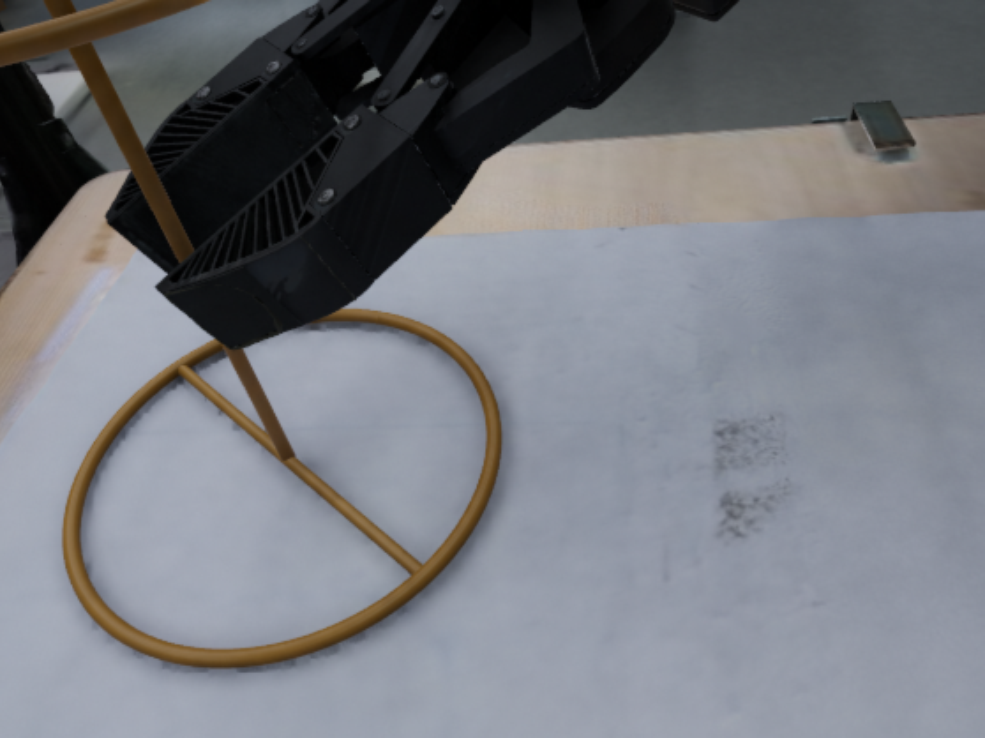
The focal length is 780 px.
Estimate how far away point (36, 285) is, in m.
0.424
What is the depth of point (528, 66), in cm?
19.0
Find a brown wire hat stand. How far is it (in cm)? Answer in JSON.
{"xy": [133, 636], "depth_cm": 24.1}
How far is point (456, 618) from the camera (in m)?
0.238
